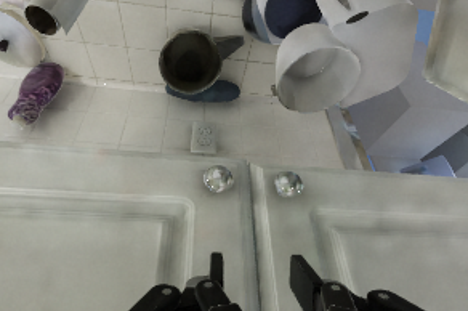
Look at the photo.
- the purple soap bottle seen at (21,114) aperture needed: 0.088 m
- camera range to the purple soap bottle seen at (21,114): 0.608 m
